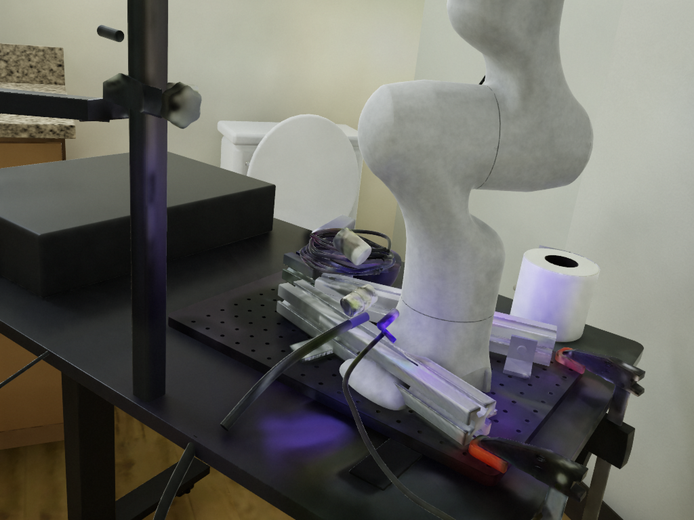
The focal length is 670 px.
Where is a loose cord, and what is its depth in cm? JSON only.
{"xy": [255, 394], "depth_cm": 67.2}
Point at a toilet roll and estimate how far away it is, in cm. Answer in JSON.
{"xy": [562, 298], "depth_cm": 90.8}
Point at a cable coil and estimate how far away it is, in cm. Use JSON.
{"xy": [319, 242], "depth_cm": 92.3}
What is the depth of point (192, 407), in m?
0.692
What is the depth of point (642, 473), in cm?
147.6
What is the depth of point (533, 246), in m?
1.770
